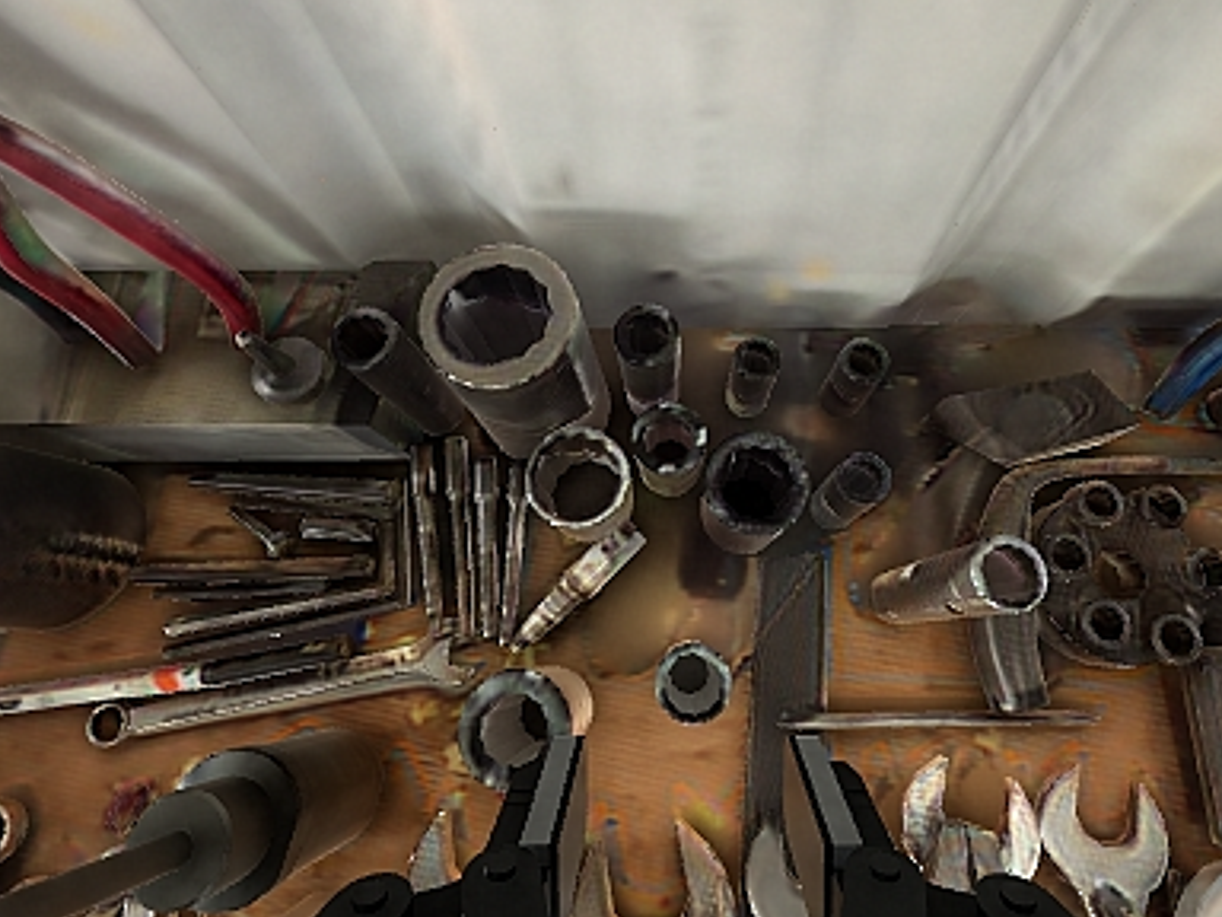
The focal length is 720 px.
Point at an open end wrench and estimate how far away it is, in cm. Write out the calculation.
Location: (1112, 864)
Opposite edges: (1069, 884), (1164, 824)
Size in pixels = sqrt((1164 - 1069)^2 + (884 - 824)^2) = 112 px
Actual size ≈ 3.7 cm
Depth = focal length * actual size / size in pixels = 720 * 3.7 / 112 = 23.8 cm
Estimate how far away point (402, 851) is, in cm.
23.7
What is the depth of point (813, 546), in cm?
26.7
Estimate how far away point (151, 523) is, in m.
0.273
